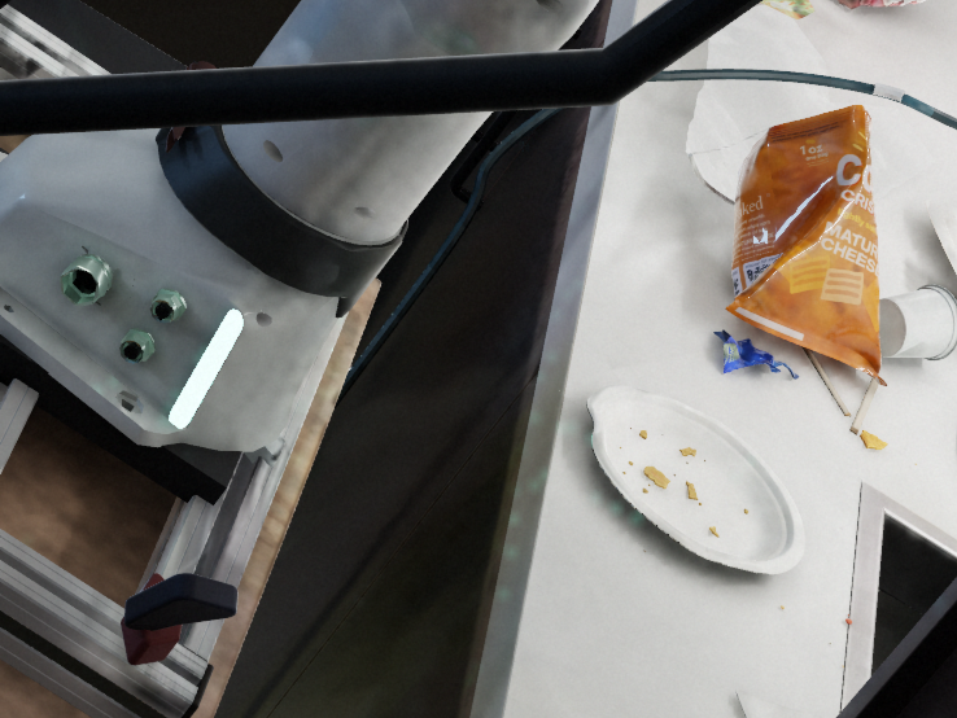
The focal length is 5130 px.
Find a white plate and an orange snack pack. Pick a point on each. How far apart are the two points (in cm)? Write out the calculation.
White plate: pixel (764, 547), depth ≈ 293.9 cm
Orange snack pack: pixel (808, 244), depth ≈ 310.9 cm
Difference in the image plane ≈ 18.6 cm
Depth difference = 310.9 − 293.9 = 17.0 cm
Total distance = √(difference in the image plane² + depth difference²) = √(18.6² + 17.0²) = 25.2 cm
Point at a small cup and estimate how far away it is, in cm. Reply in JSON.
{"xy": [907, 316], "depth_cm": 319.5}
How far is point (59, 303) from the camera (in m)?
2.639
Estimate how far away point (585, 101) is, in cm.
211.5
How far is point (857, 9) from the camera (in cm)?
358.7
